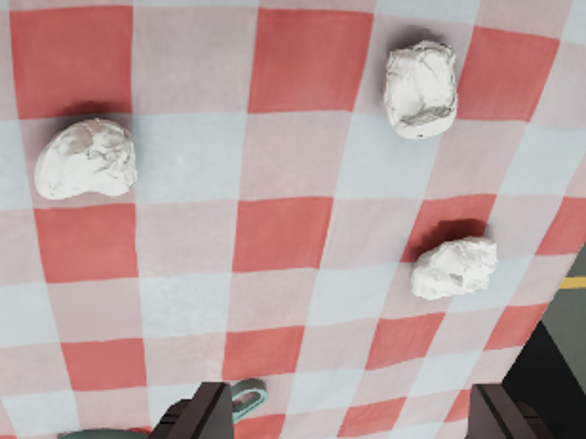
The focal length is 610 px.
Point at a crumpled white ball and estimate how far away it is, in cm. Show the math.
Pixel: (408, 90)
Opposite edges: (382, 90), (456, 90)
Span in the image = 456 - 382 = 74 px
Physical span ≈ 2.6 cm
Distance from the camera = focal length * physical span / span in the image = 610 * 2.6 / 74 = 21.4 cm
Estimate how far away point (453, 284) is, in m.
0.273
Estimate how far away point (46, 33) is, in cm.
16.7
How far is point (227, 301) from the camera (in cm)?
27.9
